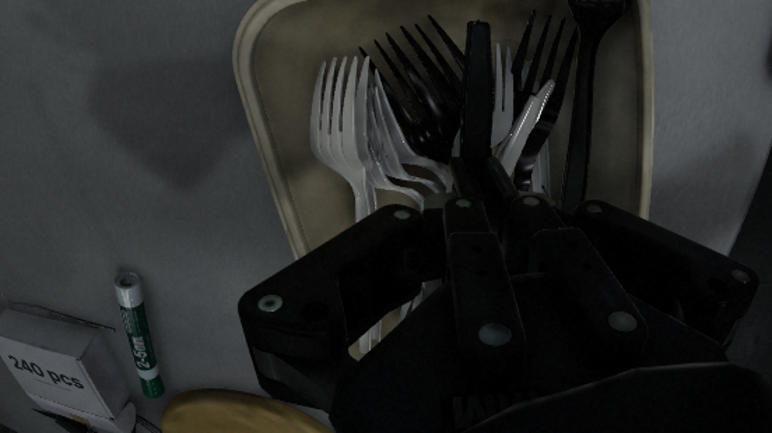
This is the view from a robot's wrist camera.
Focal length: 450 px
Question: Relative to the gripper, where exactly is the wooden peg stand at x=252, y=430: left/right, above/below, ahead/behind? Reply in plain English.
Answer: Seen from the gripper's frame, the fingertips reach the wooden peg stand by moving 14 cm left, 23 cm down and 3 cm forward.

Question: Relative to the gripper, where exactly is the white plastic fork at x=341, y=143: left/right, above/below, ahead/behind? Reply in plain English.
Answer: Seen from the gripper's frame, the fingertips reach the white plastic fork at x=341, y=143 by moving 5 cm left, 1 cm up and 1 cm forward.

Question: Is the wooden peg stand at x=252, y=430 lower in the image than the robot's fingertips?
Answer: Yes.

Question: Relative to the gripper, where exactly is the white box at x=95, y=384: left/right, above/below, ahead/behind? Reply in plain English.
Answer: Seen from the gripper's frame, the fingertips reach the white box at x=95, y=384 by moving 25 cm left, 18 cm down and 1 cm forward.

